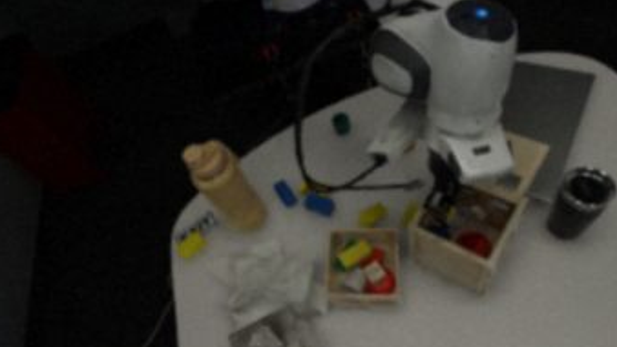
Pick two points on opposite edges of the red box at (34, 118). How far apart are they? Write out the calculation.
Real span ≈ 51.4 cm
Edge pixels: (7, 158), (64, 76)
Span in the image = sqrt((64 - 7)^2 + (158 - 76)^2) = 100 px
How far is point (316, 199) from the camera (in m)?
0.883
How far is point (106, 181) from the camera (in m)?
2.110
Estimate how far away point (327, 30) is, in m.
0.978
